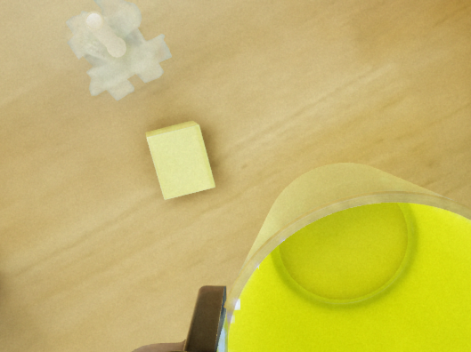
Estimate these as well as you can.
Prompt: how far is the yellow block at pixel <177, 175> in front of gripper along the direction its pointing
Tell me briefly.
Response: 161 mm forward.

Prompt: Fingertips to the stick at pixel <103, 36>, what's the distance? Tell me briefly.
Response: Around 158 mm, I'd say.

Prompt: How far is the yellow block at pixel <177, 175> laterally from where the fingertips are? Tell me briefly.
Response: That's 71 mm to the left.

